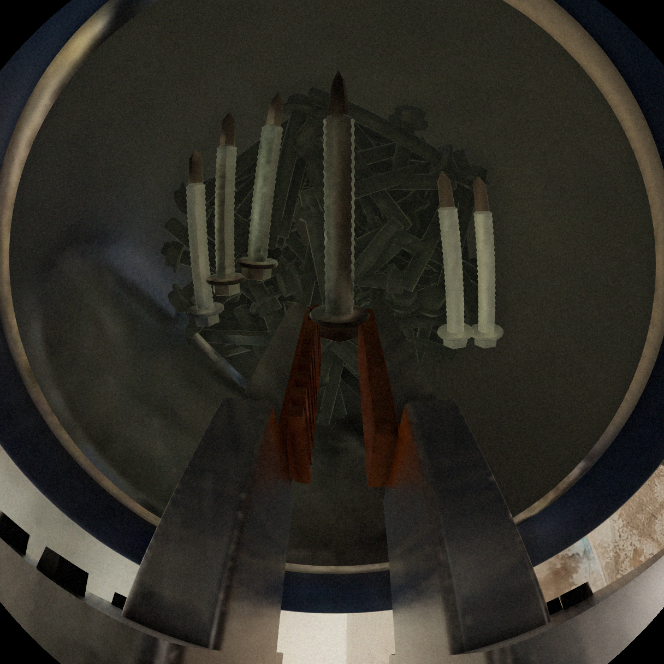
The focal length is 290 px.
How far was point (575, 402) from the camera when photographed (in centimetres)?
5.6

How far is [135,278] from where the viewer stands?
0.080 meters

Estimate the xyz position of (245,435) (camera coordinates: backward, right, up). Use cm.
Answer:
(-2.8, -0.9, -1.1)

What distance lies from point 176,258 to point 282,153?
49mm

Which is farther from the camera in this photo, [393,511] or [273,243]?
[273,243]

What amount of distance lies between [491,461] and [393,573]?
6.2cm

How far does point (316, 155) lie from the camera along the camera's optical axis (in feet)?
0.259

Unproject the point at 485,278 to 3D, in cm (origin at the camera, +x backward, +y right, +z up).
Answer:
(-8.4, 4.9, 1.7)

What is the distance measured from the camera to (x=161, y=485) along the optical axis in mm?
68

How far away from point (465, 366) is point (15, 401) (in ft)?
0.460

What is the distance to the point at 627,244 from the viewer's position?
0.035m

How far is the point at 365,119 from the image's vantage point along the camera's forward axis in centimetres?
7.0

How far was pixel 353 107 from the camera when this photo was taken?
0.223 feet

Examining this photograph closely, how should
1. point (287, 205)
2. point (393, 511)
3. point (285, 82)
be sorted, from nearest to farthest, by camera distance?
point (393, 511) < point (285, 82) < point (287, 205)

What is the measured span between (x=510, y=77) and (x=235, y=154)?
0.072m

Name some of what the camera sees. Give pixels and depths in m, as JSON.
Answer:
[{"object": "white bolt", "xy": [451, 250], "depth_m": 0.080}]

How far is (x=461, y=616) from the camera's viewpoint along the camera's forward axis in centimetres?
1.2

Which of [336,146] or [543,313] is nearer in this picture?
[336,146]
